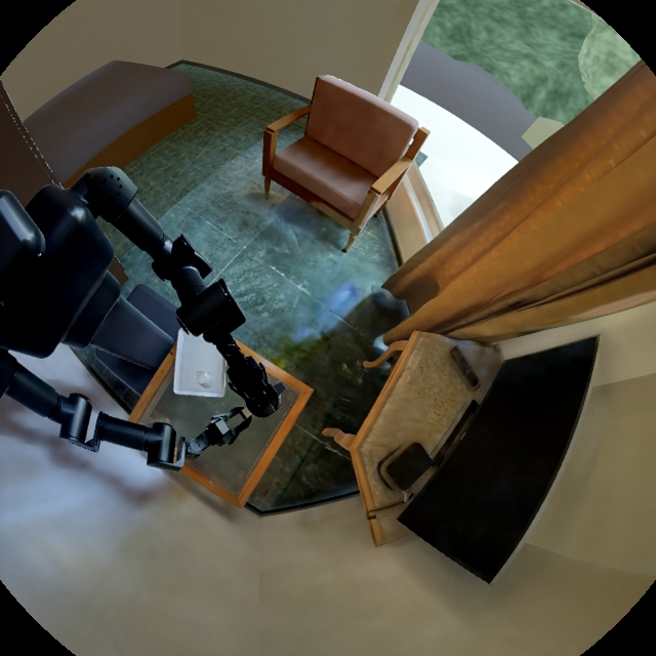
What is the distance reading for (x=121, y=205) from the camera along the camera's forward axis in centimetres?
44.8

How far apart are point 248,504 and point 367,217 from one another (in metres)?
1.65

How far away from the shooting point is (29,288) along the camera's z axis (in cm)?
30.6

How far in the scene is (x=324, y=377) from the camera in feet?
5.15

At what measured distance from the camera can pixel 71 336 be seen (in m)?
0.51

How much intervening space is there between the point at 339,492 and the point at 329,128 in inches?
82.01

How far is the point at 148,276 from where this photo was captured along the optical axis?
4.957 feet

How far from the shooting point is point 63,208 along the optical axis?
333mm

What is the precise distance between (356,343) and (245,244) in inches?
36.52

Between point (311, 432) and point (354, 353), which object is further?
point (354, 353)

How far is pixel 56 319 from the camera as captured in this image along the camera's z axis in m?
0.41

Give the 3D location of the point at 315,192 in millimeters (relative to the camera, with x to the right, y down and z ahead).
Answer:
(-74, -783, 1516)

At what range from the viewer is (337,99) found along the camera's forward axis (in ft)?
3.91

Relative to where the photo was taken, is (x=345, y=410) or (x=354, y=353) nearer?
(x=345, y=410)

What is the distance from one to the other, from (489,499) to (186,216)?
213.5 centimetres

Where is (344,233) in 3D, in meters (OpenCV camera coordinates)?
(0.116, -0.648, 1.874)

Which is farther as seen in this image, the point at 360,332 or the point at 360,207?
the point at 360,332
